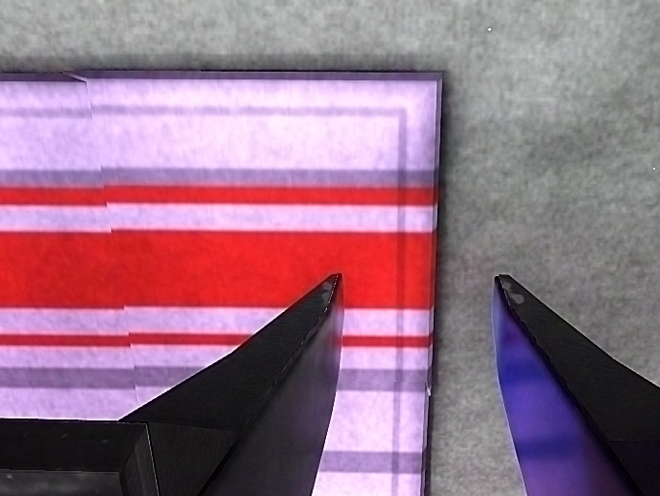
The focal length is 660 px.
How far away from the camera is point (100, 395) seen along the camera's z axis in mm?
175

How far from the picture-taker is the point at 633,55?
0.127 m

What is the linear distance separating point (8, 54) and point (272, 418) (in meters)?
0.100

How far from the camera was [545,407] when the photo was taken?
9.4 cm

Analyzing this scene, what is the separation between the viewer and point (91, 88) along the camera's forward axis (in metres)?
0.136

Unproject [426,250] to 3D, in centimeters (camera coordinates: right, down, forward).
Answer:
(2.2, 0.0, 14.7)

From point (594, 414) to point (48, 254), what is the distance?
12.3 cm

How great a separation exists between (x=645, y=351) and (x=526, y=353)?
0.077 m

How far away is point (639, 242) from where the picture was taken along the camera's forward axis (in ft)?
0.483

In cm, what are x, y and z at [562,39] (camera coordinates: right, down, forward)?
(4.7, -4.2, 12.7)

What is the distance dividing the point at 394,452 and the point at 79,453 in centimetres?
13.0

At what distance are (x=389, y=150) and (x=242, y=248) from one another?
0.040 m

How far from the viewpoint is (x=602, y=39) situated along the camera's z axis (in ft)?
0.414

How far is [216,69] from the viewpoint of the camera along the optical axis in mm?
137

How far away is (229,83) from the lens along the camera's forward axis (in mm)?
133

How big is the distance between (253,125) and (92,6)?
0.130 ft

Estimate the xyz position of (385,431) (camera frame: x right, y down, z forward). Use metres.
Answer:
(0.015, 0.046, 0.173)

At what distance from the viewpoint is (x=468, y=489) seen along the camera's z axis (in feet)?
0.613
